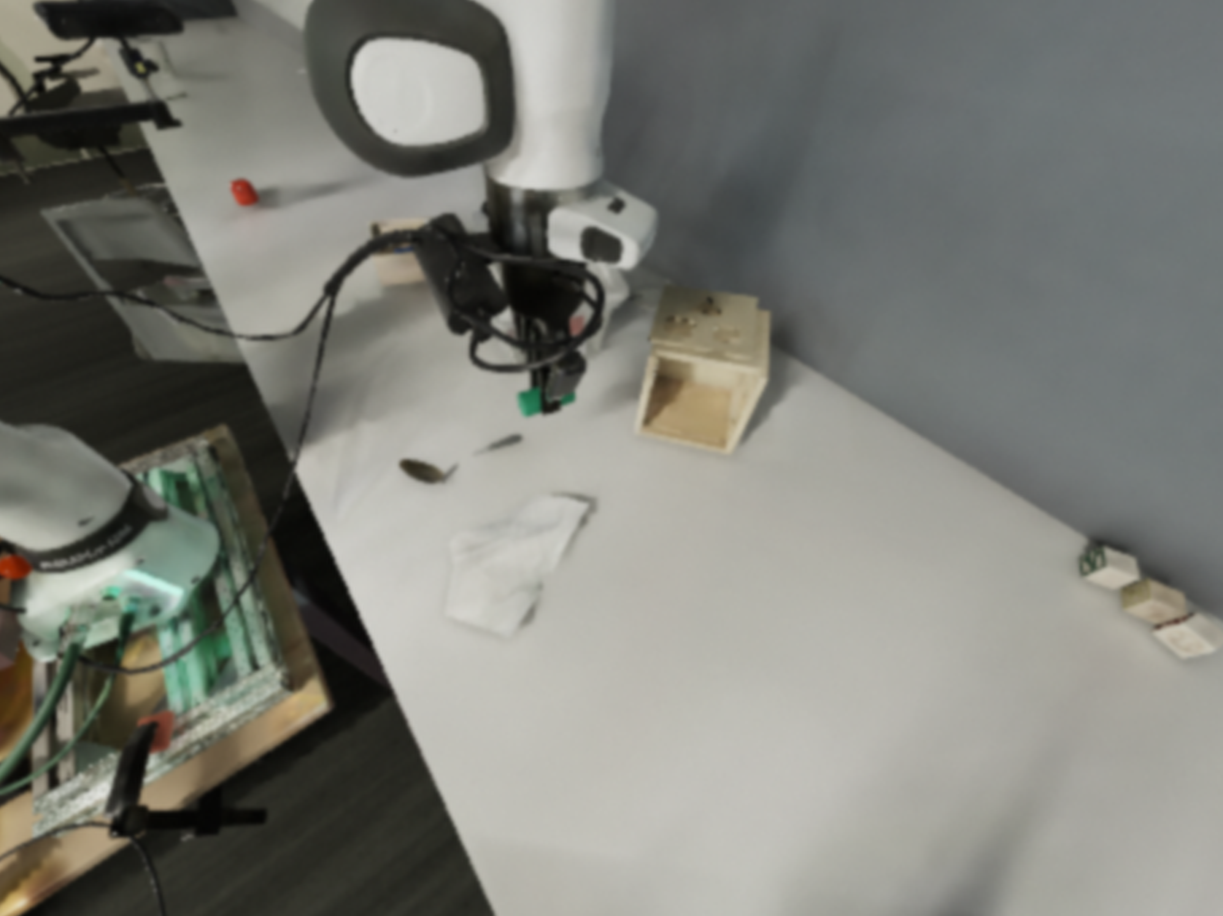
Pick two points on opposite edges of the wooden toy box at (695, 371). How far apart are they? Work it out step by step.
True size ~ 13.9 cm
Edge pixels: (648, 361), (764, 386)
Apparent size = sqrt((764 - 648)**2 + (386 - 361)**2) = 119 px
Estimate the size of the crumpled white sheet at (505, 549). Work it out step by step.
True size ~ 18.0 cm
Edge pixels: (466, 621), (535, 494)
Apparent size = sqrt((535 - 466)**2 + (621 - 494)**2) = 145 px
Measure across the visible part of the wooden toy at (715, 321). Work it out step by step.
True size ~ 12.7 cm
Edge pixels: (656, 312), (755, 328)
Apparent size = sqrt((755 - 656)**2 + (328 - 312)**2) = 100 px
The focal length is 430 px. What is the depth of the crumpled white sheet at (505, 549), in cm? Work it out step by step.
Depth = focal length * true size / apparent size = 430 * 18.0 / 145 = 53.4 cm
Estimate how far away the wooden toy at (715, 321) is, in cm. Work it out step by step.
Depth = focal length * true size / apparent size = 430 * 12.7 / 100 = 54.6 cm
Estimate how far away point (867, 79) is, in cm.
49.9
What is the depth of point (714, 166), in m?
0.70
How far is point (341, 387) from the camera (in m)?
0.71
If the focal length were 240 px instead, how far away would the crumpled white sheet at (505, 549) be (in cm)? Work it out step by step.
Depth = focal length * true size / apparent size = 240 * 18.0 / 145 = 29.8 cm
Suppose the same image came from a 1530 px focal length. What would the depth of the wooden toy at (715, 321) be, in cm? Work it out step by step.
Depth = focal length * true size / apparent size = 1530 * 12.7 / 100 = 194.3 cm
